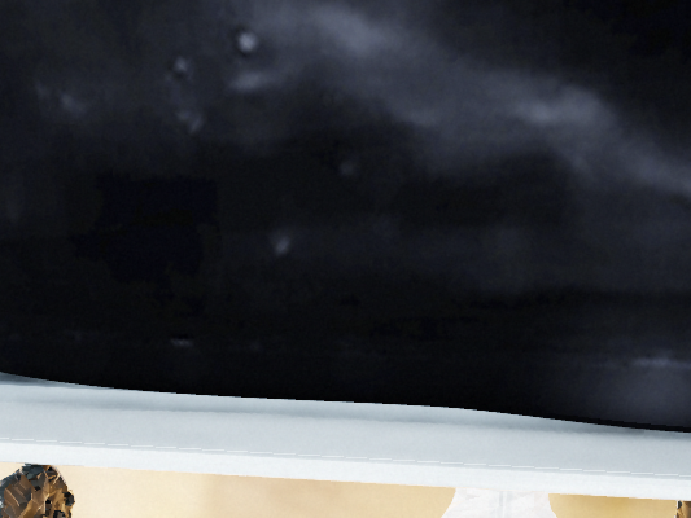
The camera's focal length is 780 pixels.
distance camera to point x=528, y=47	10 cm
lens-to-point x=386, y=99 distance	10 cm
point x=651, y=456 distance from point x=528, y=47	5 cm
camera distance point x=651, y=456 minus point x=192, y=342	-2 cm
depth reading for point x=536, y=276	11 cm
